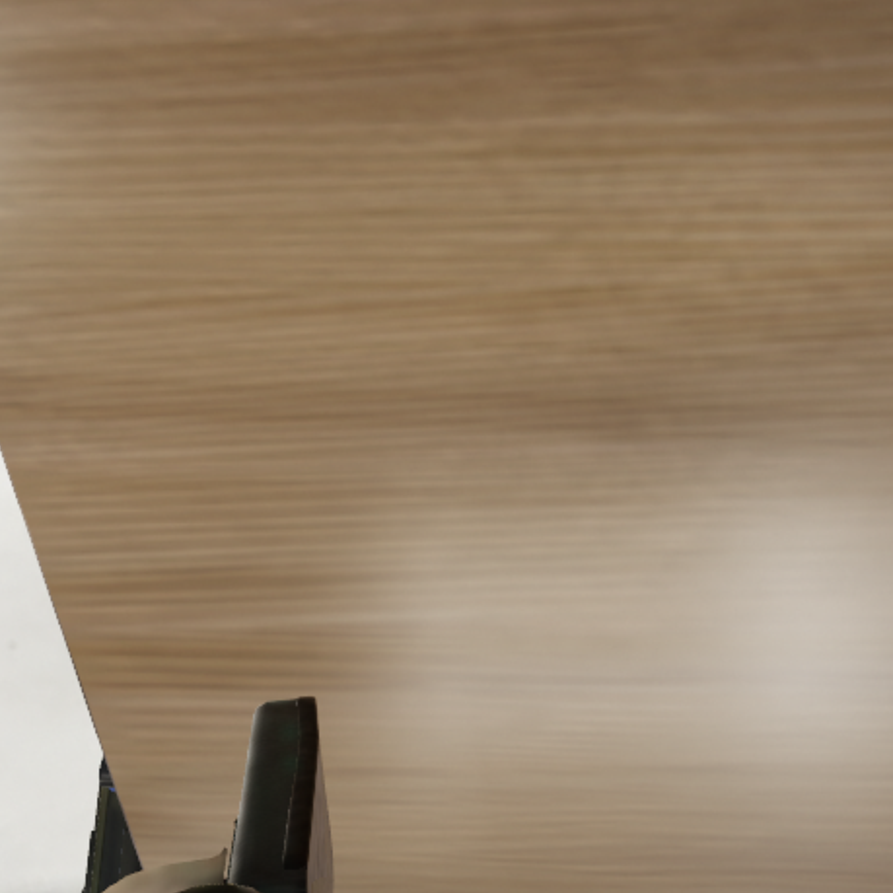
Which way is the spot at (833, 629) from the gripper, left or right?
right
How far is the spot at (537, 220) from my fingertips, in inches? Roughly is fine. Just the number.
6
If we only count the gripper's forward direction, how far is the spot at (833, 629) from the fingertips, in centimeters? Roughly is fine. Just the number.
17
